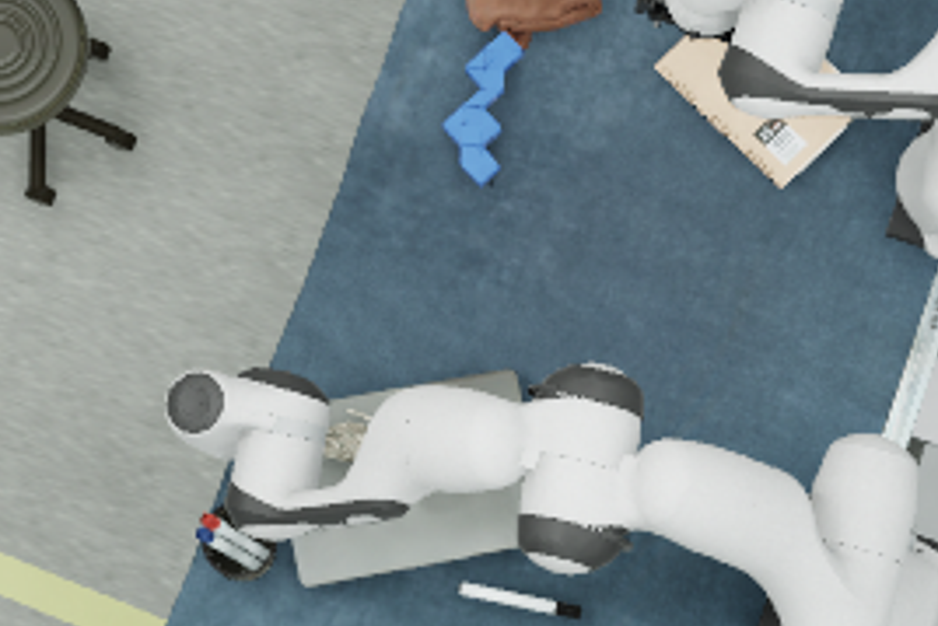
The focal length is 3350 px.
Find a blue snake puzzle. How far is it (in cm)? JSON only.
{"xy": [491, 61], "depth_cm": 409.2}
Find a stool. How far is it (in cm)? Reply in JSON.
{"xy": [29, 54], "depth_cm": 447.6}
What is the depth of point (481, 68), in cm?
409.2
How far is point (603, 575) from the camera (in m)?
3.95
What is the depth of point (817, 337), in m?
3.99
